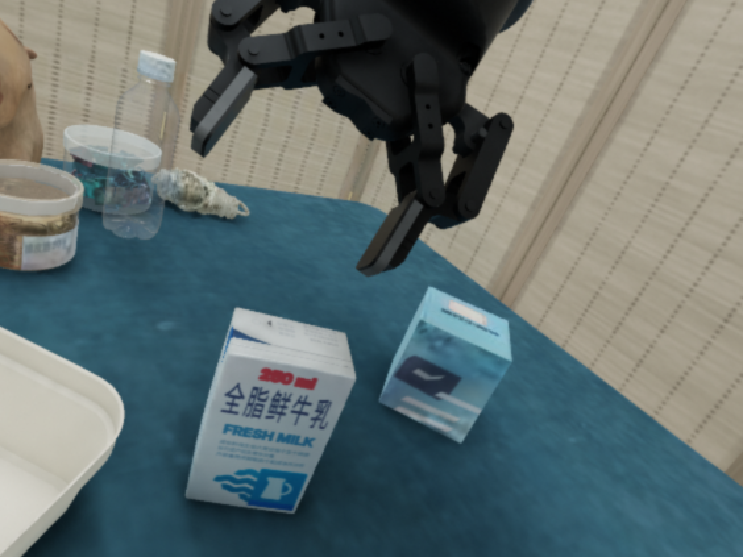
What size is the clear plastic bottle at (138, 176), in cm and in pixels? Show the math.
Physical size ~ 15.4 cm
Edges: (130, 238), (153, 79)
Size in pixels = sqrt((153 - 130)**2 + (238 - 79)**2) = 161 px
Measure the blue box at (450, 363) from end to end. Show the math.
Physical size ~ 10.7 cm
Edges: (420, 423), (478, 308)
Size in pixels = sqrt((478 - 420)**2 + (423 - 308)**2) = 129 px
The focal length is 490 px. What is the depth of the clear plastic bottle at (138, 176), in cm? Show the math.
Depth = focal length * physical size / size in pixels = 490 * 15.4 / 161 = 46.9 cm
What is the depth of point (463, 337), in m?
0.360
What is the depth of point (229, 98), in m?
0.203
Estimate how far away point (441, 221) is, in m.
0.240
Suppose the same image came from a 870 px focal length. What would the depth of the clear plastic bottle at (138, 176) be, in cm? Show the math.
Depth = focal length * physical size / size in pixels = 870 * 15.4 / 161 = 83.2 cm
